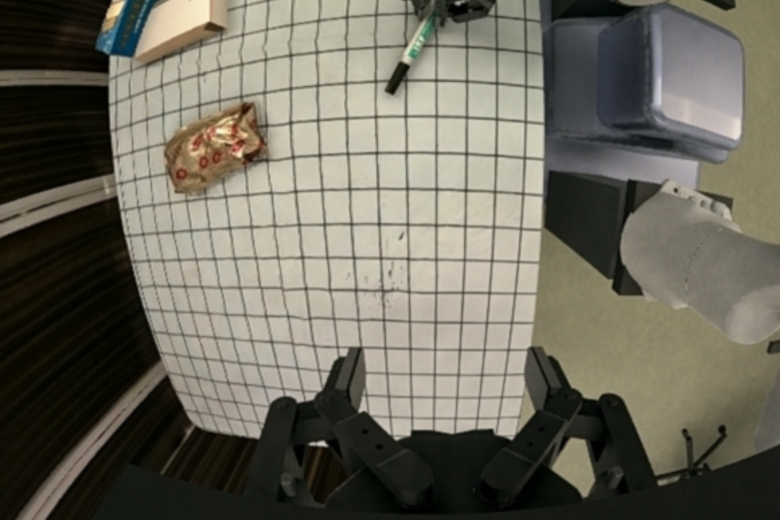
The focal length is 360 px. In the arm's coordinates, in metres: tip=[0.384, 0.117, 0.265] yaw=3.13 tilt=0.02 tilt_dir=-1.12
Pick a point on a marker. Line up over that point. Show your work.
Marker: at (421, 31)
Where the gripper would land: (438, 227)
Error right in the image ≈ -0.023 m
Error up in the image ≈ 0.259 m
Image right, in the arm's axes = (cos(yaw), sin(yaw)) = (cos(3.13), sin(3.13)) = (-1.000, 0.012)
Image up, in the arm's axes = (-sin(yaw), cos(yaw)) = (-0.012, -1.000)
Move = error right * image right + error up * image up = -0.023 * (-1.000, 0.012) + 0.259 * (-0.012, -1.000) = (0.020, -0.259) m
Goal = tip + move = (0.384, 0.117) + (0.020, -0.259) = (0.404, -0.142) m
Length of the move = sqrt(0.020^2 + (-0.259)^2) = 0.260 m
Lined up already (within 0.02 m)? 0.260 >= 0.02, so no
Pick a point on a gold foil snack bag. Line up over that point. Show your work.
Gold foil snack bag: at (210, 145)
Where the gripper would land: (438, 227)
Error right in the image ≈ -0.308 m
Error up in the image ≈ 0.132 m
Image right, in the arm's axes = (cos(yaw), sin(yaw)) = (cos(3.13), sin(3.13)) = (-1.000, 0.012)
Image up, in the arm's axes = (-sin(yaw), cos(yaw)) = (-0.012, -1.000)
Move = error right * image right + error up * image up = -0.308 * (-1.000, 0.012) + 0.132 * (-0.012, -1.000) = (0.306, -0.136) m
Goal = tip + move = (0.384, 0.117) + (0.306, -0.136) = (0.690, -0.019) m
Length of the move = sqrt(0.306^2 + (-0.136)^2) = 0.335 m
Lined up already (within 0.02 m)? 0.335 >= 0.02, so no
